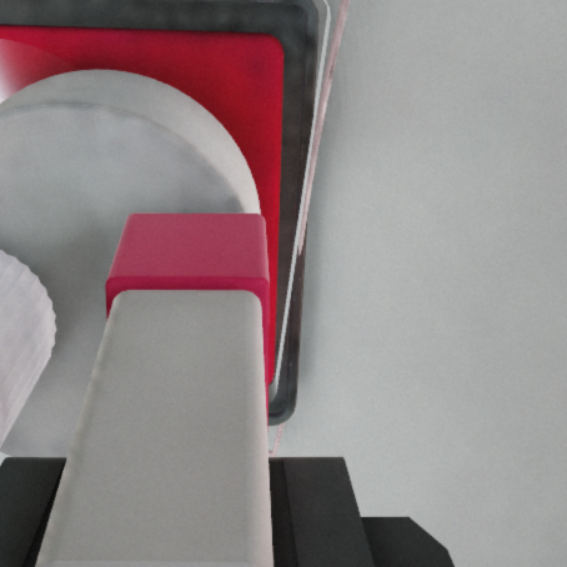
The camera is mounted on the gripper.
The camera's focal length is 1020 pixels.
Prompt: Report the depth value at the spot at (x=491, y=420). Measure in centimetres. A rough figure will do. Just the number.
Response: 21

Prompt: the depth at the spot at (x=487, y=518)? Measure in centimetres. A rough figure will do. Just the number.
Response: 22

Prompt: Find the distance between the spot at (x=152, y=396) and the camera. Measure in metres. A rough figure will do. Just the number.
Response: 0.08

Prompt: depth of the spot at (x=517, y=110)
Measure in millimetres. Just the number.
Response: 189

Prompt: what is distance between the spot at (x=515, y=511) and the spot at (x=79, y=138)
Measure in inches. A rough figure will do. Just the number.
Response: 5

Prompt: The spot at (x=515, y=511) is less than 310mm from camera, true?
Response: yes

